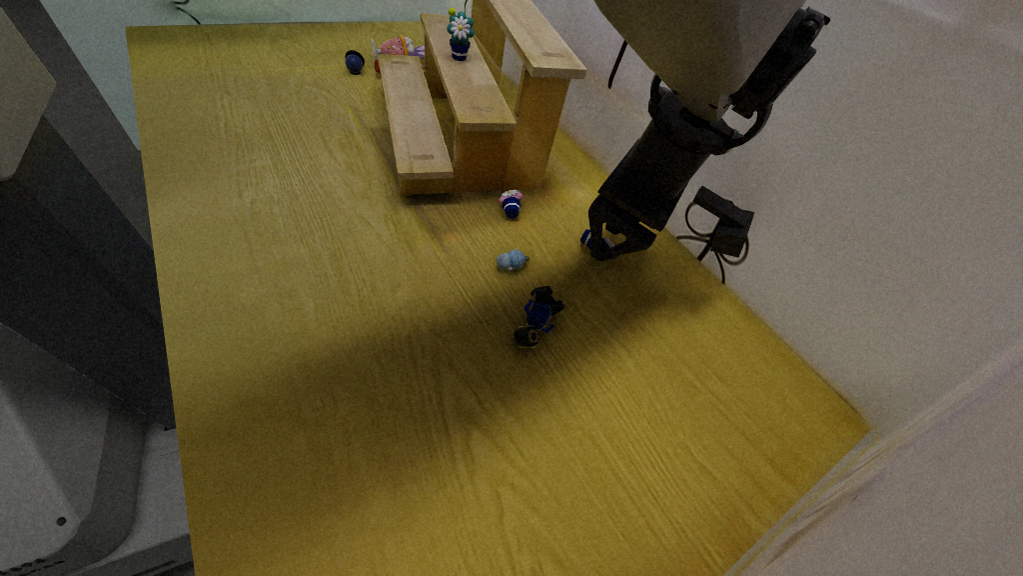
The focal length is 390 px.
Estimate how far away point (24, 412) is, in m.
0.52
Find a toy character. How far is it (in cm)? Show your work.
Pixel: (543, 302)
Edges: (528, 347), (551, 289)
Apparent size = √((551 − 528)² + (347 − 289)²) = 62 px
Real size ≈ 6.2 cm
Distance = focal length × real size / apparent size = 390 × 6.2 / 62 = 39.0 cm
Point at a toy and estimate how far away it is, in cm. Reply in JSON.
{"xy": [465, 32], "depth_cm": 45.3}
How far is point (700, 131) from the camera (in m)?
0.30
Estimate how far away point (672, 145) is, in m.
0.30
